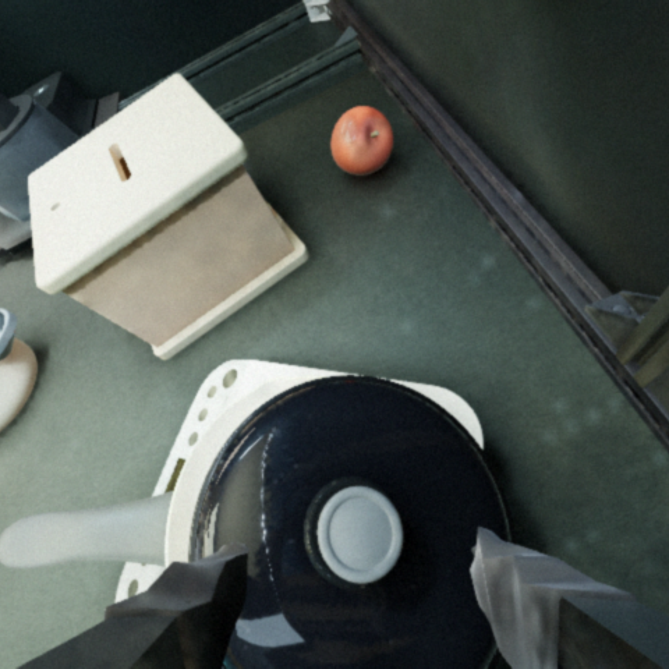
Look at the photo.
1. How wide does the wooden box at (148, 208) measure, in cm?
approximately 13.6 centimeters
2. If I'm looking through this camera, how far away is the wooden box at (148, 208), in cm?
approximately 21.4 centimeters
